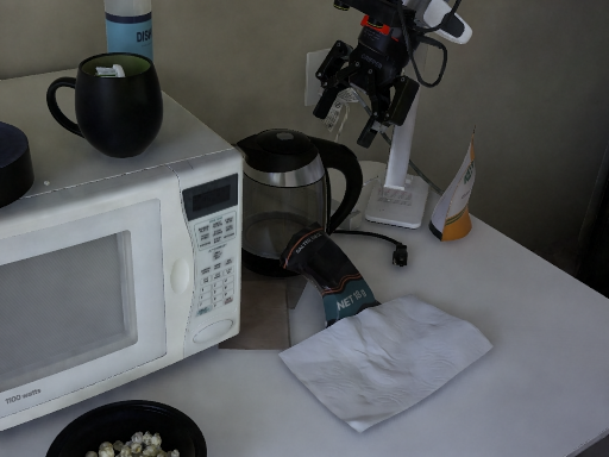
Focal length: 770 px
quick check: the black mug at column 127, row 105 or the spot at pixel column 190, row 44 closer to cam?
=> black mug at column 127, row 105
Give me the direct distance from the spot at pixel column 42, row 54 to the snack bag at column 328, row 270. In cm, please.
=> 54.9
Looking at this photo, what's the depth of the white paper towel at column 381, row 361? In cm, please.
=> 111.8
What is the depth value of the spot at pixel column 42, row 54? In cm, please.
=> 117.3
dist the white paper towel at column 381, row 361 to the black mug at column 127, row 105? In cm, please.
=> 51.4
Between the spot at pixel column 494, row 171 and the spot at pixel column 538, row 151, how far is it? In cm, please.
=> 17.1
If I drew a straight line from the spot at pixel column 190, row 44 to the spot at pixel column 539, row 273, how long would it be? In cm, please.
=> 72.4
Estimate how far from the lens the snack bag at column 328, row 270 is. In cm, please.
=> 118.0
